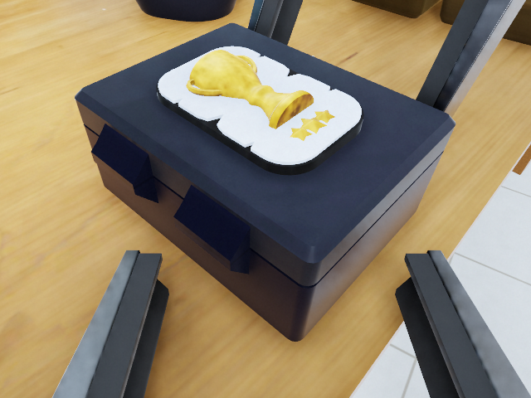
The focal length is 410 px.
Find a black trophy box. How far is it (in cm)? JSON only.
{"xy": [229, 128], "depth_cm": 13.8}
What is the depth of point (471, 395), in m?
0.098
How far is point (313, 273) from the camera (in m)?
0.115
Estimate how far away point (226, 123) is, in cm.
14.0
